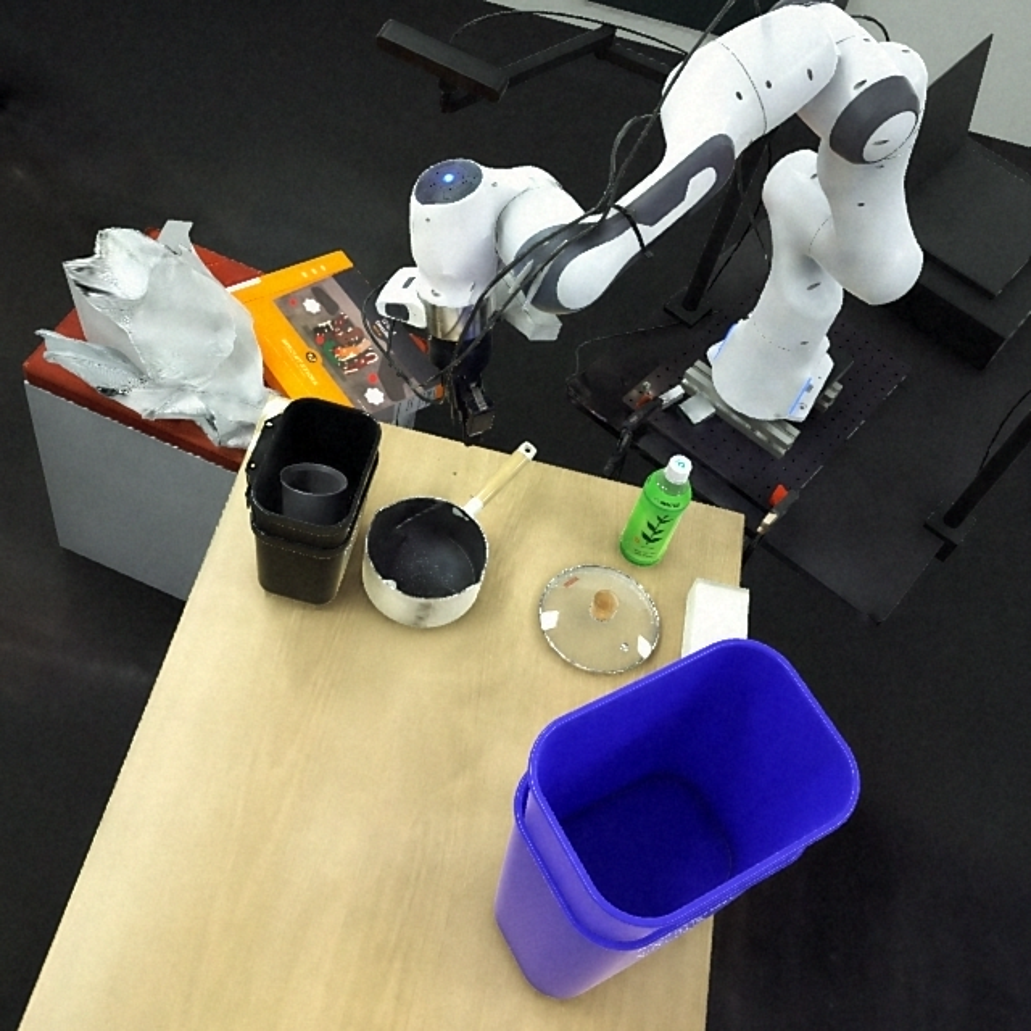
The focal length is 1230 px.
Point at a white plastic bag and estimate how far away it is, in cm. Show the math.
Position in the image: (165, 326)
Opposite edges: (125, 405), (209, 271)
Size in pixels = √((209 - 125)² + (405 - 271)²) = 158 px
Physical size ≈ 24.5 cm
Depth = focal length × physical size / size in pixels = 1230 × 24.5 / 158 = 190.7 cm
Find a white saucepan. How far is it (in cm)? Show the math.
Position in the image: (426, 553)
Opposite edges: (391, 503), (487, 542)
Size in pixels = √((487 - 391)² + (542 - 503)²) = 104 px
Physical size ≈ 14.0 cm
Depth = focal length × physical size / size in pixels = 1230 × 14.0 / 104 = 165.6 cm
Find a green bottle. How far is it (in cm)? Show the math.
Position in the image: (641, 527)
Opposite edges: (633, 507), (674, 528)
Size in pixels = √((674 - 633)² + (528 - 507)²) = 46 px
Physical size ≈ 6.3 cm
Depth = focal length × physical size / size in pixels = 1230 × 6.3 / 46 = 168.5 cm
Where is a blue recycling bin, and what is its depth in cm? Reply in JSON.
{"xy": [630, 846], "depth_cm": 137.1}
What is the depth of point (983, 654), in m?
2.71
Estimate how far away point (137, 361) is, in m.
1.88
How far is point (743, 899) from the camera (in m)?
2.29
